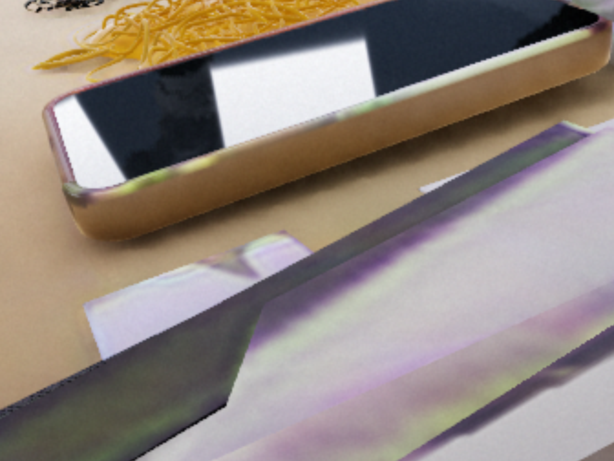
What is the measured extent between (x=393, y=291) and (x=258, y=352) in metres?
0.02

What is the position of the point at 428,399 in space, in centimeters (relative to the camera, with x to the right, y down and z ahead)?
(1.4, 1.9, 8.2)

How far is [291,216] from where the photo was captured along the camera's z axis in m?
0.18

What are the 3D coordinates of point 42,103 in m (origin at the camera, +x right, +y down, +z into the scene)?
(-0.098, -0.047, 0.269)

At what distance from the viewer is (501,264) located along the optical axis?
0.353ft

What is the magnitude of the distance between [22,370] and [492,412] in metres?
0.10

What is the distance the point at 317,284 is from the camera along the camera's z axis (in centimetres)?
11.0

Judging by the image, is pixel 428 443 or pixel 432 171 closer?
pixel 428 443

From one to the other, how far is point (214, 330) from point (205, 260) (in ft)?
0.19

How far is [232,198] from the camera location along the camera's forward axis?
0.609ft

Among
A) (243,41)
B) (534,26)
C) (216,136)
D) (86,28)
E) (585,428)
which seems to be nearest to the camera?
(585,428)

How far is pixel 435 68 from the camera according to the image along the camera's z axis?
20.2cm

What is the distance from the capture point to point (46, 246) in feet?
0.61

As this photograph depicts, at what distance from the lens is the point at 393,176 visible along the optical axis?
194 millimetres

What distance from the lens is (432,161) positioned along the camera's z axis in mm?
198

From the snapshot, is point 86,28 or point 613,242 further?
point 86,28

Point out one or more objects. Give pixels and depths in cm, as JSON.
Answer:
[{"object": "black phone", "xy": [220, 125], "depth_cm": 19.5}]
